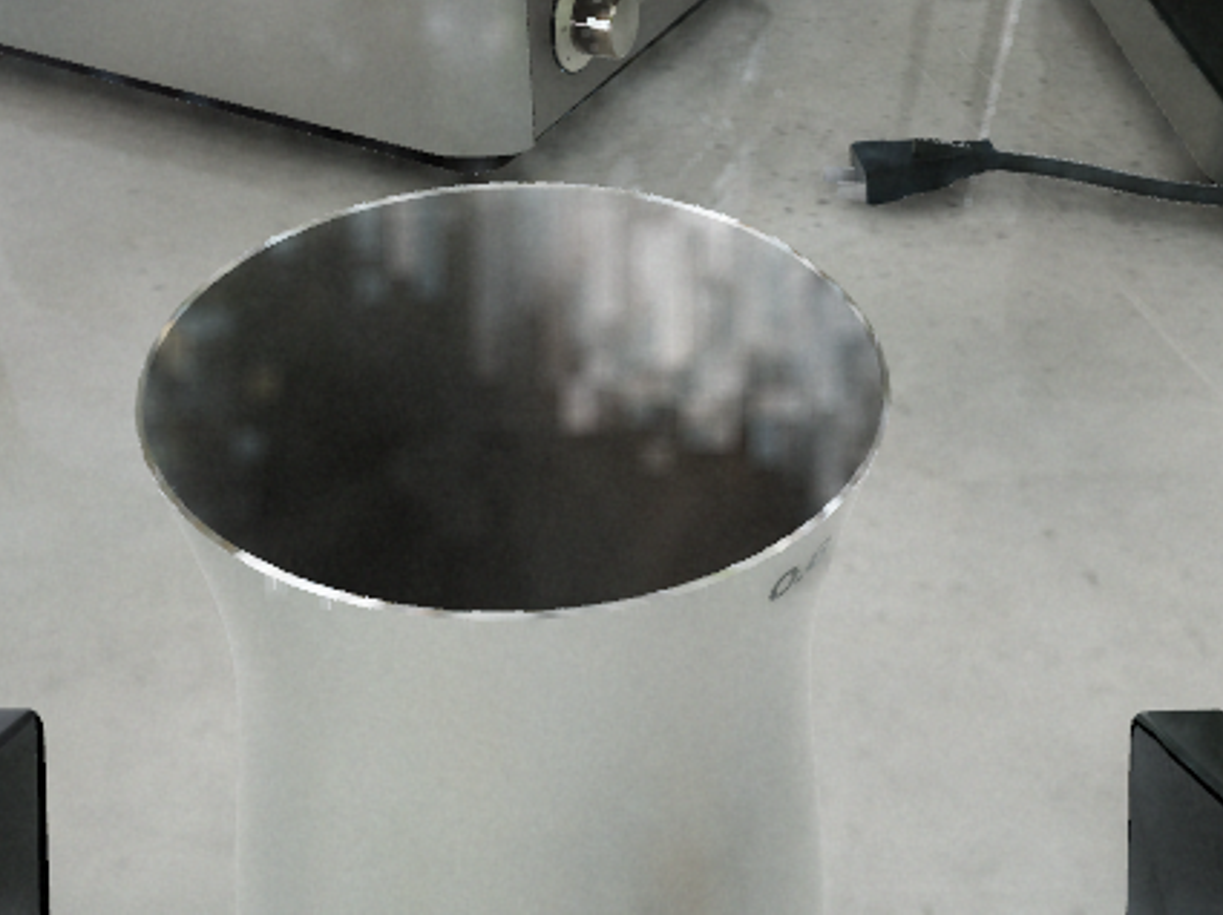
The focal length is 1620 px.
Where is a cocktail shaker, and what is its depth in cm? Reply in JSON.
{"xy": [505, 407], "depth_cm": 22.5}
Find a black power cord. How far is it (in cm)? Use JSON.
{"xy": [893, 182], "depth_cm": 53.3}
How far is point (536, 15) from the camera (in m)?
0.518
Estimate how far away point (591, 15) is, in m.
0.529
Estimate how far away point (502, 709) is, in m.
0.157
